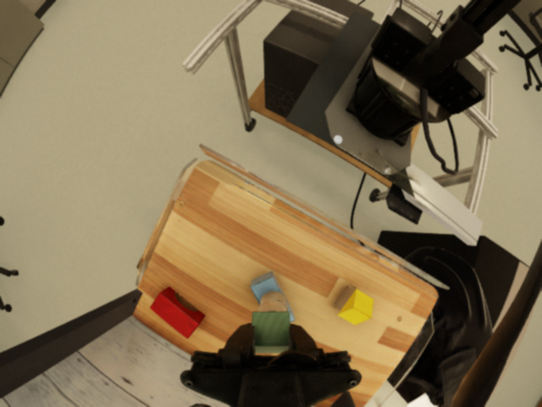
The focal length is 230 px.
[INFO] measured depth of the blue block at (262, 281): 24 cm
[INFO] 3D dist the beige cylinder at (280, 296) to the yellow roof block at (362, 313): 9 cm
[INFO] estimated depth of the beige cylinder at (280, 296): 23 cm
[INFO] estimated 3D distance, the wooden cube at (340, 304) to the blue block at (262, 281): 10 cm
[INFO] the surface at (346, 275) compared to the green roof block at (270, 322), nearer: the green roof block at (270, 322)
[INFO] deeper object, the wooden cube at (340, 304) vs the surface at (422, 7): the surface at (422, 7)
